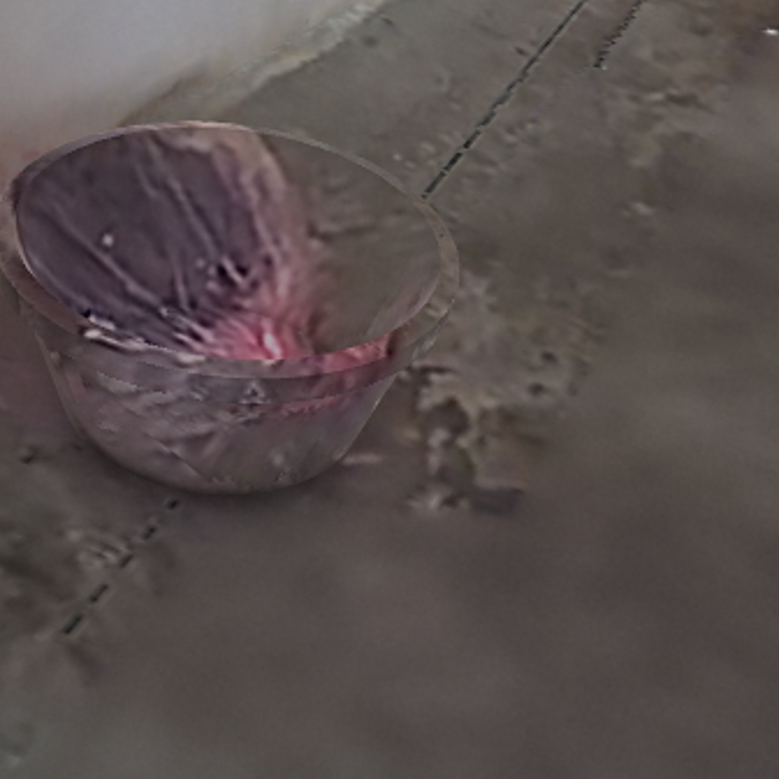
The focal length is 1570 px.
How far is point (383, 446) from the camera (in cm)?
64.6
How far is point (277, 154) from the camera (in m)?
0.675
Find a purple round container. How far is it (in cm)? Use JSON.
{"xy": [202, 239], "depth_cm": 68.6}
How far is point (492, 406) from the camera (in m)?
0.676
